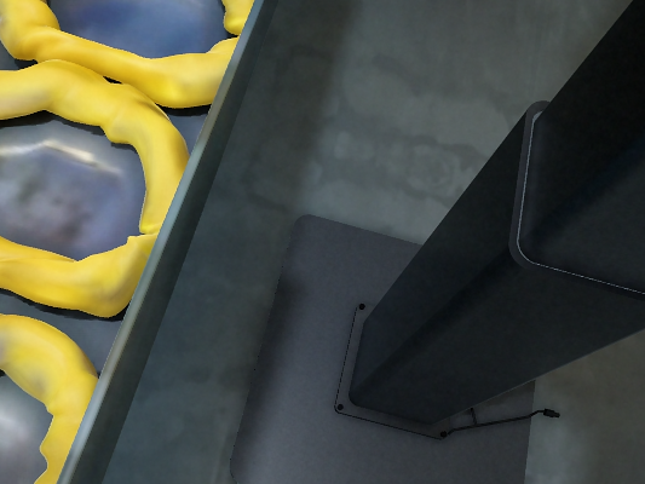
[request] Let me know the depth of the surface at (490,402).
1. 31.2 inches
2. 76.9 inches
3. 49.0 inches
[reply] 3. 49.0 inches
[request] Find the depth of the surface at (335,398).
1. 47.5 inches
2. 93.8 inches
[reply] 1. 47.5 inches
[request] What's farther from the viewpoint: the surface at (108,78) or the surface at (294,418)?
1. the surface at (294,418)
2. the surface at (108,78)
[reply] 1. the surface at (294,418)
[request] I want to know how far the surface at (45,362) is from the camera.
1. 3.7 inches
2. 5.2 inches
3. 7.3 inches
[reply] 2. 5.2 inches
